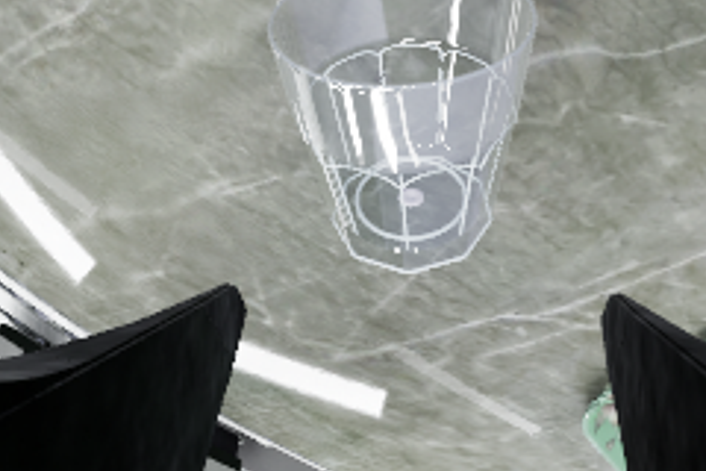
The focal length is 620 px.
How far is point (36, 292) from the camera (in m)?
0.33
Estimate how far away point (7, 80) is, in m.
0.25
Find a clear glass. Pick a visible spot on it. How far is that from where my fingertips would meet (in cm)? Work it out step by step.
Where the fingertips would meet: at (415, 283), depth ≈ 13.5 cm
Clear glass: at (442, 42), depth ≈ 23.5 cm
Forward = object depth - fingertip depth = 23.5 - 13.5 = 10.0 cm
Right of the fingertips ≈ 0.6 cm
Down from the fingertips ≈ -7.3 cm
Straight-line distance = sqrt(forward^2 + right^2 + down^2) = sqrt(10.0^2 + 0.6^2 + (-7.3)^2) = 12.4 cm
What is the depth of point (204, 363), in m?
0.12
